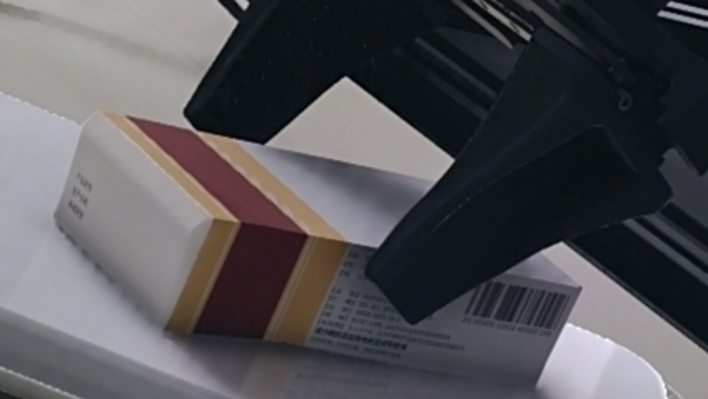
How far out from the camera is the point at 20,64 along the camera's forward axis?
0.961 meters

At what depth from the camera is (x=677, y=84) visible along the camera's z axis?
0.744 meters

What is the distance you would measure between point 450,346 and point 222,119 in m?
0.087

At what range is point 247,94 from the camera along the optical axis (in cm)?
82.9

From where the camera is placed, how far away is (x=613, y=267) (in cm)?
113.4

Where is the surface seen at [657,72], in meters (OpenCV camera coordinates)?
(0.073, -0.031, 0.757)

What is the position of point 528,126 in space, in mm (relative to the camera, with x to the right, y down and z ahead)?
(41, -17, 745)

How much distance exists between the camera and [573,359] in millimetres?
861

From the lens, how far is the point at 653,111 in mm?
751

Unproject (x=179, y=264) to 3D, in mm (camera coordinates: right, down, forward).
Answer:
(-41, 15, 745)

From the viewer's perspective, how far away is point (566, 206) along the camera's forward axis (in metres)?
0.770

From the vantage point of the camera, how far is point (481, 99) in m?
1.214

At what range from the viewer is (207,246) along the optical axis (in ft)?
2.442

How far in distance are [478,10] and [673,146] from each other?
10.6 cm
